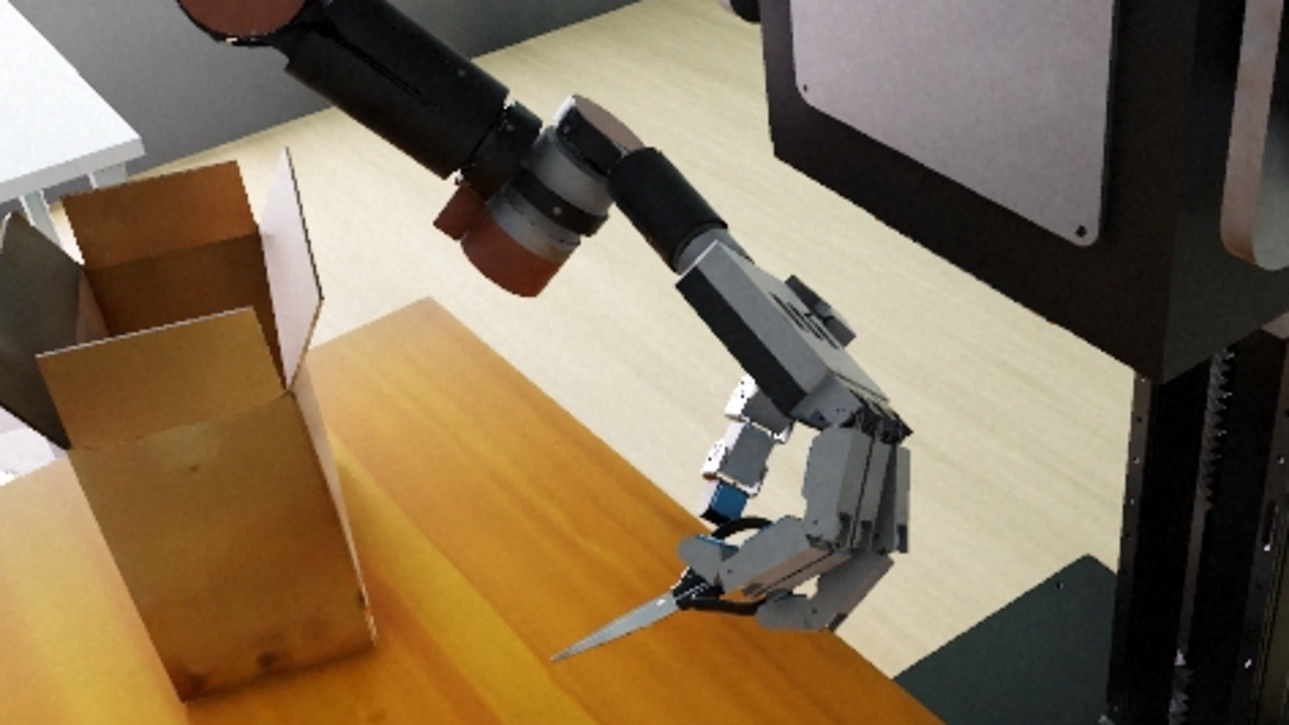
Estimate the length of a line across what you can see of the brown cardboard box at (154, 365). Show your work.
True size ≈ 34.9 cm
Opposite edges: (117, 185), (223, 690)
Size in pixels = √((223 − 117)² + (690 − 185)²) = 516 px
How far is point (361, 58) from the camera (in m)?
0.835
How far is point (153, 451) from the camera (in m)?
0.777
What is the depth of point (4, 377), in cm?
74.9
